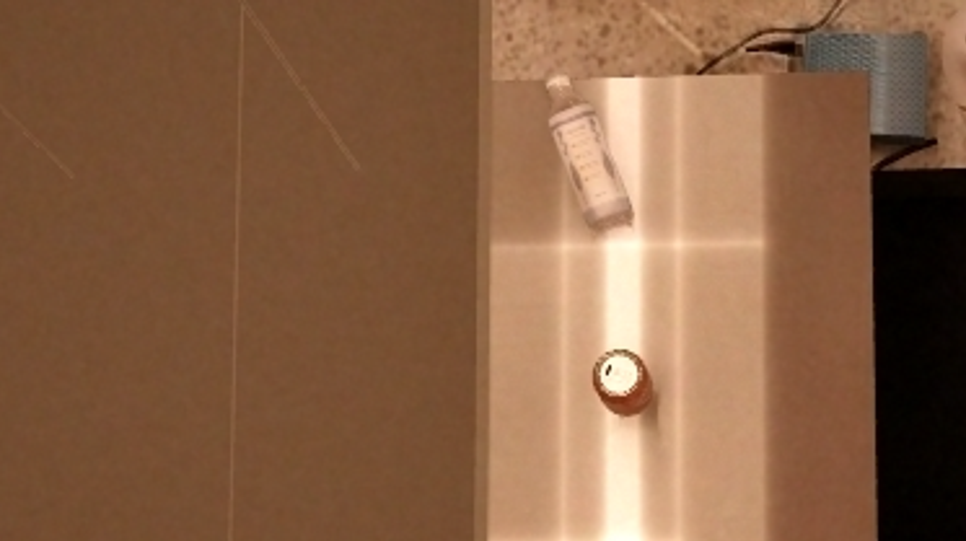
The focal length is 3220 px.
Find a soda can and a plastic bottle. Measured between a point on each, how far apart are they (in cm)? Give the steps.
Soda can: at (635, 386), depth ≈ 381.1 cm
Plastic bottle: at (586, 135), depth ≈ 393.6 cm
Difference in the image plane ≈ 31.4 cm
Depth difference = 393.6 − 381.1 = 12.5 cm
Distance = √(difference in the image plane² + depth difference²) = √(31.4² + 12.5²) = 33.8 cm
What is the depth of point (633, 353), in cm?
383.2
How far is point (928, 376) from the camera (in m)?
4.385
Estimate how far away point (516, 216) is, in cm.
399.1
